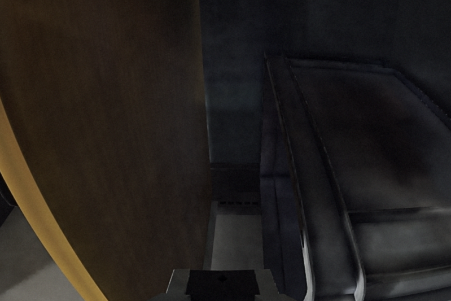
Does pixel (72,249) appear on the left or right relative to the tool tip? left
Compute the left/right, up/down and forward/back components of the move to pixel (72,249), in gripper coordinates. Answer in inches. 3.5 left, 0.8 down, 2.5 forward
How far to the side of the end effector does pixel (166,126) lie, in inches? 2.8 left
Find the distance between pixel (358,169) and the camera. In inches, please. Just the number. 12.5
